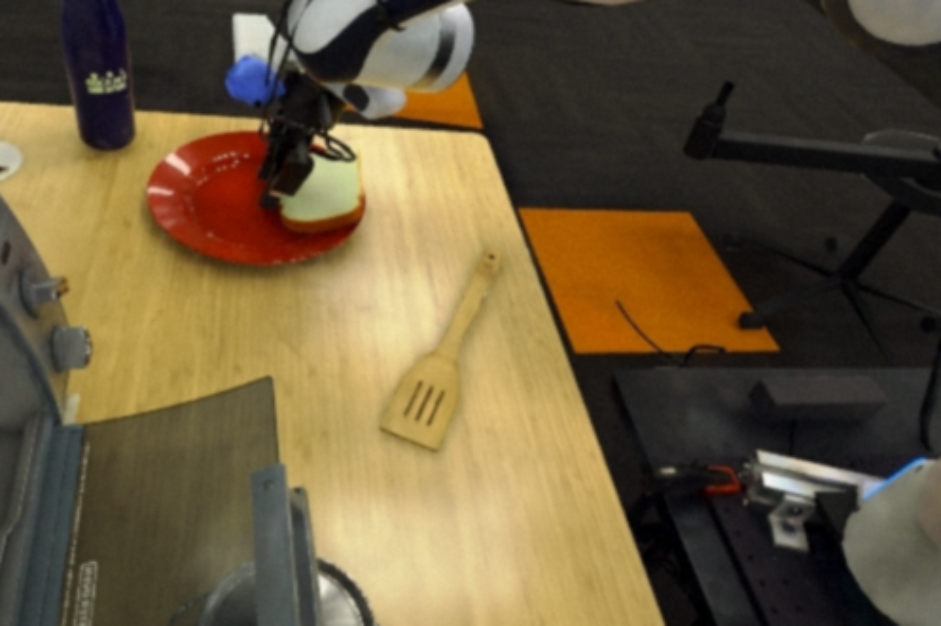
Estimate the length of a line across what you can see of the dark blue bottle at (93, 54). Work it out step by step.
Actual size: about 7.2 cm
Endpoints: (64, 59), (128, 50)
Size in pixels = sqrt((128 - 64)^2 + (59 - 50)^2) = 65 px
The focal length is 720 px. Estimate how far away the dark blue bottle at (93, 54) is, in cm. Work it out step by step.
Depth = focal length * actual size / size in pixels = 720 * 7.2 / 65 = 79.8 cm
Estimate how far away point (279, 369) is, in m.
0.705
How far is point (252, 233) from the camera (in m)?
0.837
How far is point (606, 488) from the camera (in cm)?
65.8
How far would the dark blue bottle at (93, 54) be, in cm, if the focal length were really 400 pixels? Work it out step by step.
Depth = focal length * actual size / size in pixels = 400 * 7.2 / 65 = 44.3 cm
